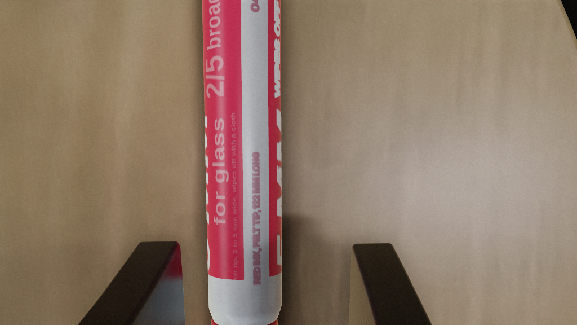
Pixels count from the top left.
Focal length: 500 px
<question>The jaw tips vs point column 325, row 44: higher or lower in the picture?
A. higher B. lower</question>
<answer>B. lower</answer>
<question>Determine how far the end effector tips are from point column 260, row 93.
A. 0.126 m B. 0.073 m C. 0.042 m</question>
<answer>C. 0.042 m</answer>
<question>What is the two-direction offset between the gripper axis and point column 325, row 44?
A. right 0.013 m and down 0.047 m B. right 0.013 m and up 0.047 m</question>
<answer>B. right 0.013 m and up 0.047 m</answer>
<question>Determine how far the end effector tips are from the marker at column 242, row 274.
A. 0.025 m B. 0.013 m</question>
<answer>B. 0.013 m</answer>
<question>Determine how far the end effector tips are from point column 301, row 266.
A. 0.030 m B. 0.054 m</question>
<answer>A. 0.030 m</answer>
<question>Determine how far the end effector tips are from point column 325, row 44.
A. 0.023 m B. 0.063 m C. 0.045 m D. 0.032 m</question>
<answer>B. 0.063 m</answer>
